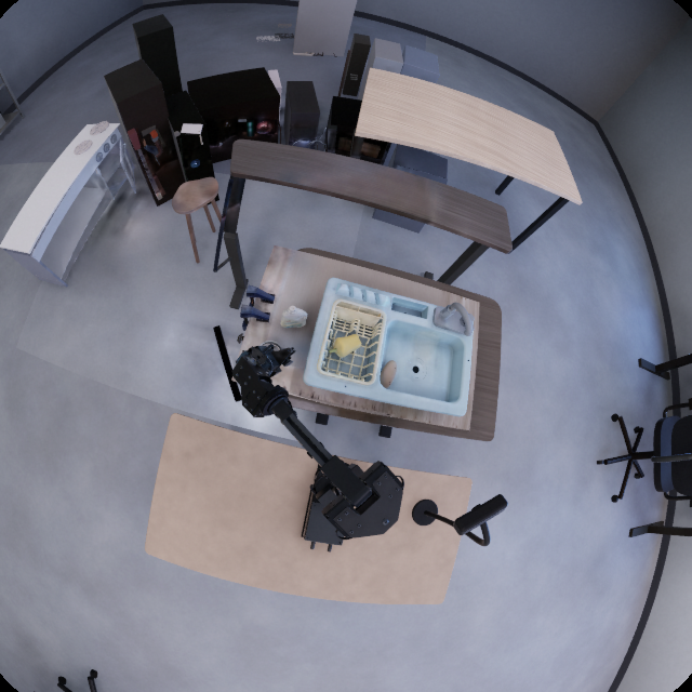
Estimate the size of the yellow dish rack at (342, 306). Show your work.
Real span ≈ 18.1 cm
Edge pixels: (344, 379), (363, 304)
Span in pixels = √((363 − 344)² + (379 − 304)²) = 77 px
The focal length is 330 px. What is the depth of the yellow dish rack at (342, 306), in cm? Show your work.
Depth = focal length × real span / span in pixels = 330 × 18.1 / 77 = 77.6 cm
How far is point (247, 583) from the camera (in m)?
0.625
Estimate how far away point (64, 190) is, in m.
1.086
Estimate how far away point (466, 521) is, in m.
0.421
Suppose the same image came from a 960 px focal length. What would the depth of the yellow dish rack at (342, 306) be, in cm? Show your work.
Depth = focal length × real span / span in pixels = 960 × 18.1 / 77 = 225.7 cm
